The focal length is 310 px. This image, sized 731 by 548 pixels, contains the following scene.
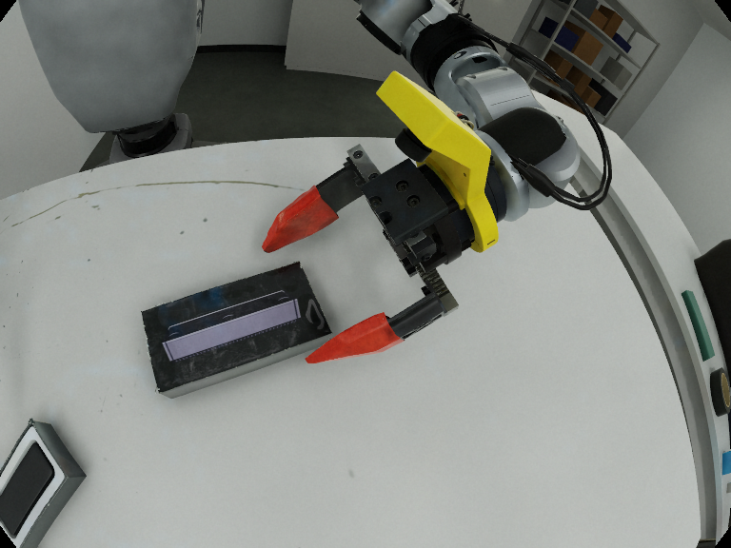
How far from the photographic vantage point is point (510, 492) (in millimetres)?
171

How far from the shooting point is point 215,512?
0.128 meters

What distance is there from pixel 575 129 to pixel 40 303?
0.960 metres

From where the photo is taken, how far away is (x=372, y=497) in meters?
0.156

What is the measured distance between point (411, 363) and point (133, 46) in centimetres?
38.3

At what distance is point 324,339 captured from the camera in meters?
0.187

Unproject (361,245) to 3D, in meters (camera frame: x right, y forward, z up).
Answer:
(-0.004, 0.252, 0.023)

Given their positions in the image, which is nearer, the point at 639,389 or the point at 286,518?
the point at 286,518

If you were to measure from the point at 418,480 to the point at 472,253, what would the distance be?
0.670 ft

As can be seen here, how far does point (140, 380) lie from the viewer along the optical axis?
0.507 feet

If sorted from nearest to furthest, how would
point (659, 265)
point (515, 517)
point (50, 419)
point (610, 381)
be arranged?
point (50, 419) < point (515, 517) < point (610, 381) < point (659, 265)

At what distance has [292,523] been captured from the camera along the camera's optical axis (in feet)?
0.448

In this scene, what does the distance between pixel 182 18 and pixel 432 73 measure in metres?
0.246

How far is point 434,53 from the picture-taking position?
0.171 m

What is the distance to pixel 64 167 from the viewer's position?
94.2 centimetres

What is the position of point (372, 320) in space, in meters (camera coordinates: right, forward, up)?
(0.003, 0.144, -0.022)
